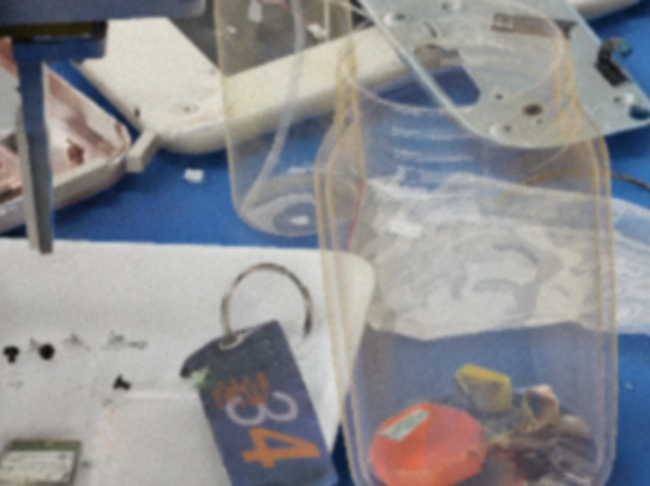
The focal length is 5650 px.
Looking at this photo, what's the depth of the point at (x=173, y=327)? No need to be exact. approximately 1.6 m
i need the depth for the point at (x=217, y=402)
No need to be exact. approximately 1.6 m
What distance separates the blue key tag at (x=262, y=452) from the camera? No need to be exact. approximately 1.6 m
